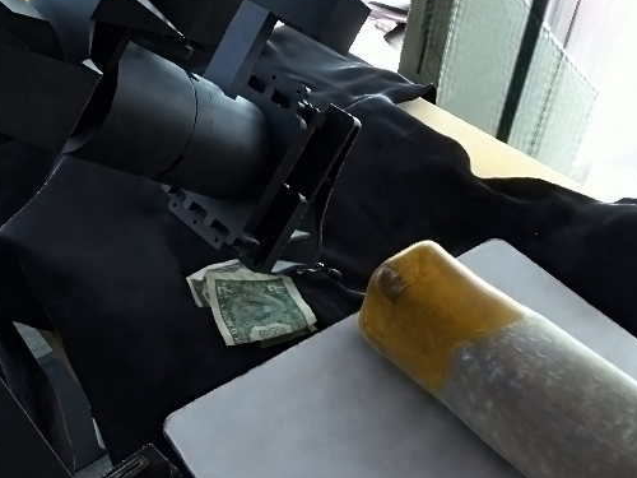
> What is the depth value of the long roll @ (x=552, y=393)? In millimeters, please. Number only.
355
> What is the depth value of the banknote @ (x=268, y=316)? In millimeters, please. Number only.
466
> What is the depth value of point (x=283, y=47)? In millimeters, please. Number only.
764
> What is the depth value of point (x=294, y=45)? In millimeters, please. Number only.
774
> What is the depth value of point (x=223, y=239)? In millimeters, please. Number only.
382
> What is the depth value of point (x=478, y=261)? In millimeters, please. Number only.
516
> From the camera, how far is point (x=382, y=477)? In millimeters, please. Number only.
375
